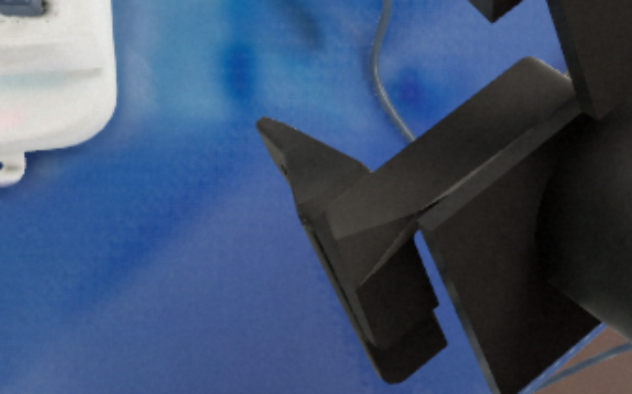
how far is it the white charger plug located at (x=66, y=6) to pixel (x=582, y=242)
About 248 millimetres apart.
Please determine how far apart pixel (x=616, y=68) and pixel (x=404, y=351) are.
About 107 millimetres.
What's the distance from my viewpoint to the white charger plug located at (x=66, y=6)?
579 millimetres, roughly.
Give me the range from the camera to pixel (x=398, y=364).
About 445 millimetres from the camera.
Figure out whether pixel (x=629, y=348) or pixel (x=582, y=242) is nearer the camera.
The closer one is pixel (x=582, y=242).
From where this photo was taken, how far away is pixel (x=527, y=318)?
I'd estimate 419 millimetres.
